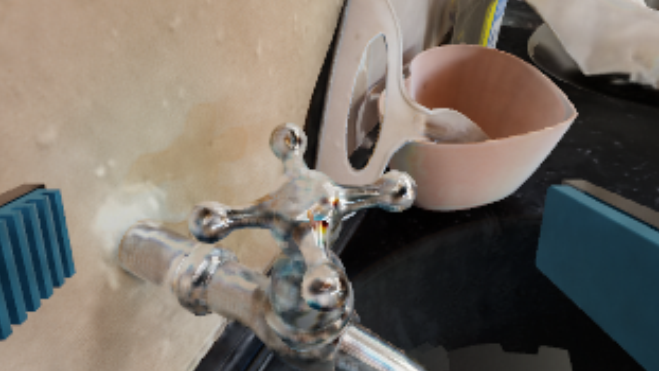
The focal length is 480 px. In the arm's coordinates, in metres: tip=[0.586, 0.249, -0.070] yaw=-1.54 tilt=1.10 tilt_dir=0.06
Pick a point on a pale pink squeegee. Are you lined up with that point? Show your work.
Pale pink squeegee: pixel (354, 22)
Where the gripper would land if lowered vertically: (307, 260)
Error right in the image ≈ 0.023 m
Error up in the image ≈ 0.192 m
Image right, in the arm's axes = (cos(yaw), sin(yaw)) = (cos(-1.54), sin(-1.54)) = (0.031, -1.000)
Image up, in the arm's axes = (-sin(yaw), cos(yaw)) = (1.000, 0.031)
Move = error right * image right + error up * image up = 0.023 * (0.031, -1.000) + 0.192 * (1.000, 0.031) = (0.193, -0.017) m
Goal = tip + move = (0.586, 0.249) + (0.193, -0.017) = (0.779, 0.232) m
Distance to move = sqrt(0.193^2 + (-0.017)^2) = 0.194 m
Lined up (within 0.02 m)? 0.194 >= 0.02, so no
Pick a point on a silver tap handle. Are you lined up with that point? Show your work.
Silver tap handle: pixel (310, 219)
Where the gripper would land if lowered vertically: (307, 260)
Error right in the image ≈ 0.001 m
Error up in the image ≈ 0.008 m
Image right, in the arm's axes = (cos(yaw), sin(yaw)) = (cos(-1.54), sin(-1.54)) = (0.031, -1.000)
Image up, in the arm's axes = (-sin(yaw), cos(yaw)) = (1.000, 0.031)
Move = error right * image right + error up * image up = 0.001 * (0.031, -1.000) + 0.008 * (1.000, 0.031) = (0.008, -0.001) m
Goal = tip + move = (0.586, 0.249) + (0.008, -0.001) = (0.594, 0.248) m
Distance to move = sqrt(0.008^2 + (-0.001)^2) = 0.008 m
Lined up (within 0.02 m)? 0.008 < 0.02, so yes
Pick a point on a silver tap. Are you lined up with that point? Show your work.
Silver tap: pixel (342, 348)
Where the gripper would land if lowered vertically: (307, 260)
Error right in the image ≈ 0.006 m
Error up in the image ≈ 0.010 m, ignoring height (the point only appears below the landing spot because of the viewpoint)
Image right, in the arm's axes = (cos(yaw), sin(yaw)) = (cos(-1.54), sin(-1.54)) = (0.031, -1.000)
Image up, in the arm's axes = (-sin(yaw), cos(yaw)) = (1.000, 0.031)
Move = error right * image right + error up * image up = 0.006 * (0.031, -1.000) + 0.010 * (1.000, 0.031) = (0.010, -0.006) m
Goal = tip + move = (0.586, 0.249) + (0.010, -0.006) = (0.596, 0.243) m
Distance to move = sqrt(0.010^2 + (-0.006)^2) = 0.012 m
Lined up (within 0.02 m)? 0.012 < 0.02, so yes
